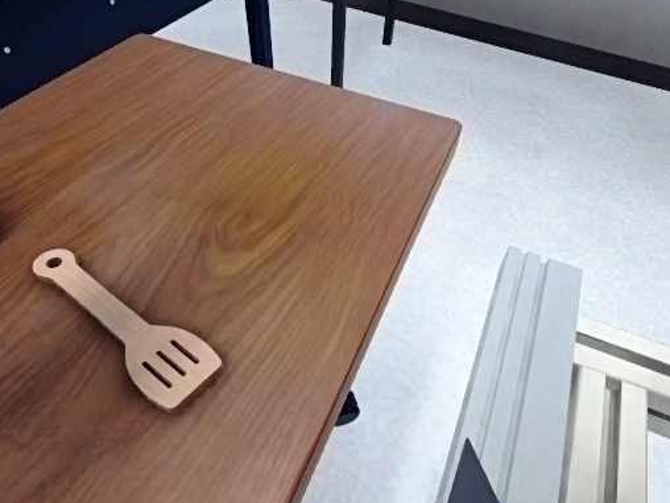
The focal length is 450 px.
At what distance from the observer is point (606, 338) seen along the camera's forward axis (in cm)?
24.8

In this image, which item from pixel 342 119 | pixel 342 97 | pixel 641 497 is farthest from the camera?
pixel 342 97

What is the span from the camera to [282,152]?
0.422 m

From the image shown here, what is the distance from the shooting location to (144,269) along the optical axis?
1.056 feet

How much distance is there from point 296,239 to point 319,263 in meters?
0.030

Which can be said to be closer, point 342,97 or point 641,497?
point 641,497

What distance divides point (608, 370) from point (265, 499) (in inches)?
7.76

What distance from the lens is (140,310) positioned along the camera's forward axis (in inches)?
11.73

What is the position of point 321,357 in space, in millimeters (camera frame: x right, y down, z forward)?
(-8, 66, 277)

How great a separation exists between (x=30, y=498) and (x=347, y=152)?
1.103 feet

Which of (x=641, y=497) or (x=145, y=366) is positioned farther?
(x=145, y=366)

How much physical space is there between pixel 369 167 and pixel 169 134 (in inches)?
7.36

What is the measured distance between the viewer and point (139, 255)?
0.331m

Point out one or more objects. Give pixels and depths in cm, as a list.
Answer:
- wooden spatula (145, 350): 26.7 cm

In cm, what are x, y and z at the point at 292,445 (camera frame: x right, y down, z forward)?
(-2.3, 10.6, 23.9)

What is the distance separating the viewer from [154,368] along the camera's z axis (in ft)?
0.851

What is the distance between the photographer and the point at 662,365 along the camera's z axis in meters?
0.244

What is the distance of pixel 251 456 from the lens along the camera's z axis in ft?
0.771
